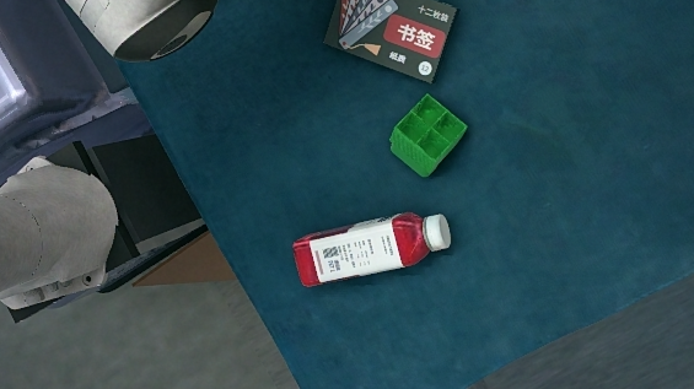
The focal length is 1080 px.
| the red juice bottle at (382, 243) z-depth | 1.3 m |
